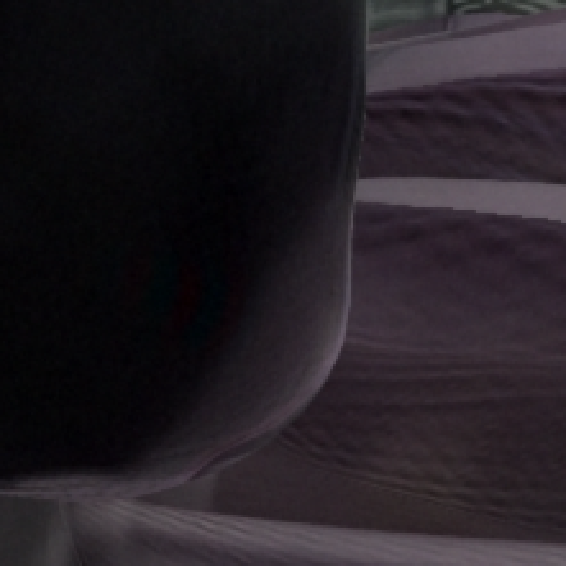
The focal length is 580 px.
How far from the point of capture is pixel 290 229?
135mm

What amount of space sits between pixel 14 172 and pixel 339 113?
76 millimetres

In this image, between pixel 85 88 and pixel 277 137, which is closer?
pixel 85 88

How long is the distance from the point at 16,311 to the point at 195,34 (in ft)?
0.215

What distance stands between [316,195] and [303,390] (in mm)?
58

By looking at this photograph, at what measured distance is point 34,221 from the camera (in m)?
0.103

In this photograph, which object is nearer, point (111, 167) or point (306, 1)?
point (111, 167)

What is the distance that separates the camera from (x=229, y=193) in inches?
4.76

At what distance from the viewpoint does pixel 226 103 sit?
116 mm

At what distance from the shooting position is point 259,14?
4.67 inches

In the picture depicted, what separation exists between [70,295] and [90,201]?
0.019m

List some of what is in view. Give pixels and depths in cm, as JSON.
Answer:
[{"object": "long rounded cylinder", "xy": [113, 98], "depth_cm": 10.4}]

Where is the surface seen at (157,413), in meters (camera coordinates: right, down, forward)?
(-0.029, 0.029, 0.127)

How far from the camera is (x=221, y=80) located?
0.375 feet

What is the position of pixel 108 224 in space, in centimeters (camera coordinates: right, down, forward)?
(-3.3, -1.2, 10.8)

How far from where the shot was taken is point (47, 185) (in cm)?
10.2

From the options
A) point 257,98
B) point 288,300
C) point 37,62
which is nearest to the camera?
point 37,62

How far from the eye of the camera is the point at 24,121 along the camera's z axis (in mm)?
100
